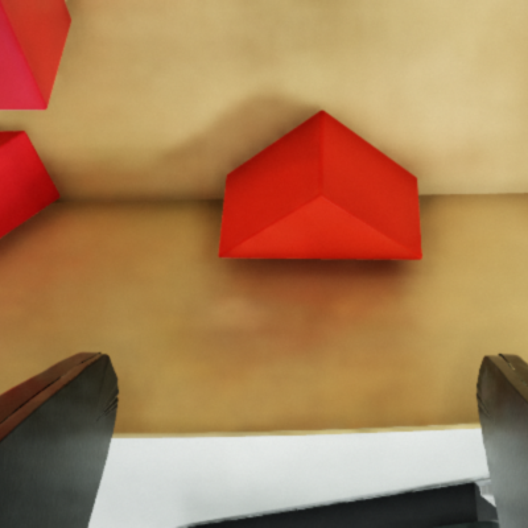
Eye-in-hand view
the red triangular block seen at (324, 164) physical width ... 4.8 cm.
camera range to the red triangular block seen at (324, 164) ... 18.0 cm.
